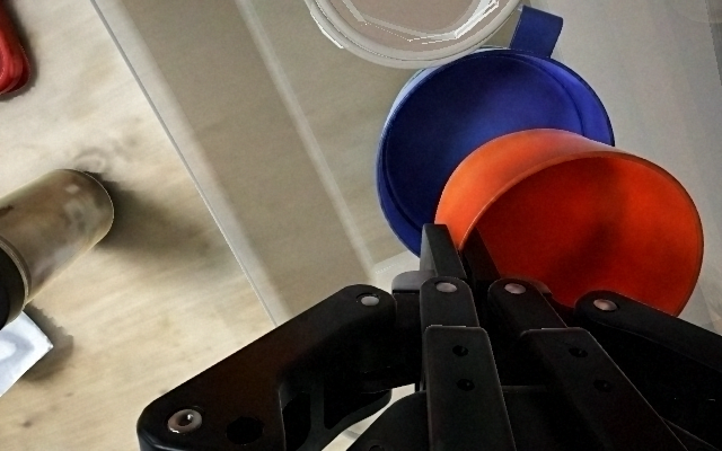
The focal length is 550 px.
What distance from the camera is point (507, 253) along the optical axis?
0.666 ft

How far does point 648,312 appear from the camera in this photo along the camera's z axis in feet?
0.383

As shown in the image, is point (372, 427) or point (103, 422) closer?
point (372, 427)

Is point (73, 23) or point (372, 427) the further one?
point (73, 23)

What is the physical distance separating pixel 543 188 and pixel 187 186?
0.206 m

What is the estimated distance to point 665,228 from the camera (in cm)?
17.0

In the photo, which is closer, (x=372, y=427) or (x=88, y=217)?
(x=372, y=427)

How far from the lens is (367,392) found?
0.123 m

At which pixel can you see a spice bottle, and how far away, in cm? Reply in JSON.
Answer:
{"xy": [29, 222], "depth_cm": 25.3}

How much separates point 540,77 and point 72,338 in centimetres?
32.7

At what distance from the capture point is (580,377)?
0.294 feet

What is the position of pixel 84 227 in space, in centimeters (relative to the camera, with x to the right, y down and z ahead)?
(-14.5, 0.1, 28.7)

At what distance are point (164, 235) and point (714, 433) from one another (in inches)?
11.46

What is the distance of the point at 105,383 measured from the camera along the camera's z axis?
0.372 m

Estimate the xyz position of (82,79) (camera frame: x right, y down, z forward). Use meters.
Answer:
(-0.150, -0.079, 0.295)

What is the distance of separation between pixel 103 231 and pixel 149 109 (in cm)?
7.5

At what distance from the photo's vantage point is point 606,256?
0.199 meters

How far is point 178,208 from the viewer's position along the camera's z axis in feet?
1.056
